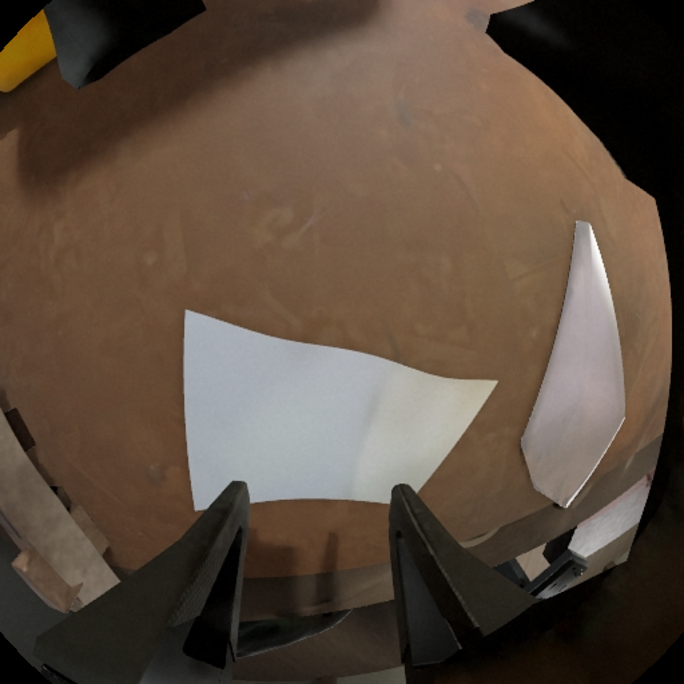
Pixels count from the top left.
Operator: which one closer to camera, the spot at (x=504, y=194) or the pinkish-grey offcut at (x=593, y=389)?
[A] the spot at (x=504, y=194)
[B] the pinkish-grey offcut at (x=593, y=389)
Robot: [A]
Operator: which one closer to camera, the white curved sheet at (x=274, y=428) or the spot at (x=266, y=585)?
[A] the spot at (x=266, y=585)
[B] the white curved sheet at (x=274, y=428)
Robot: [B]
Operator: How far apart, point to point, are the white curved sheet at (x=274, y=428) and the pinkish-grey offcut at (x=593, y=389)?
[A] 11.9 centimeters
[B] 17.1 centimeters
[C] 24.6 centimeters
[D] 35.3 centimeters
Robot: [C]
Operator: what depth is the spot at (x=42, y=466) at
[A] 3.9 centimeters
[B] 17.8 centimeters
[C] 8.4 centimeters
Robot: [B]
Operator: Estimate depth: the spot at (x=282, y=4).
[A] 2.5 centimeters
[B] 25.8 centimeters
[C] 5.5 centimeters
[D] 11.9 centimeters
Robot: [D]
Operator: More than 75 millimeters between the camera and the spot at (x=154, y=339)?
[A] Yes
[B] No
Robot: [A]
